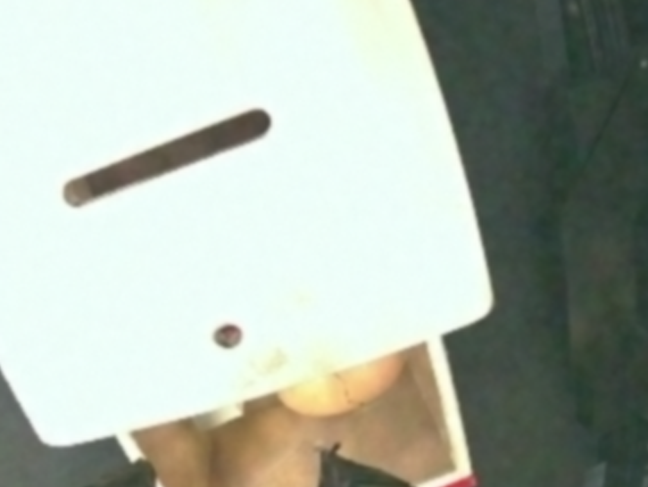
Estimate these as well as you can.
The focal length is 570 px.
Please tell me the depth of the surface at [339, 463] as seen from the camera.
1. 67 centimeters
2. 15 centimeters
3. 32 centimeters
2
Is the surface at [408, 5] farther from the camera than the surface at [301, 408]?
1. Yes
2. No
2
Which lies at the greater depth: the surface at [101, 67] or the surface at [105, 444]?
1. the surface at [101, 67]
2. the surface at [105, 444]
2
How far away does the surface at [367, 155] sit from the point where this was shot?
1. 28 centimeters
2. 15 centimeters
2
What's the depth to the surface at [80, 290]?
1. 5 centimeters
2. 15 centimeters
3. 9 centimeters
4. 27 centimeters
2
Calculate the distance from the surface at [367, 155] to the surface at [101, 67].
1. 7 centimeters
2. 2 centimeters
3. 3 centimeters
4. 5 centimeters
1
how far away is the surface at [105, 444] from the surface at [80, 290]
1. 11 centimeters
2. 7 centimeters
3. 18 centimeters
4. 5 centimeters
3
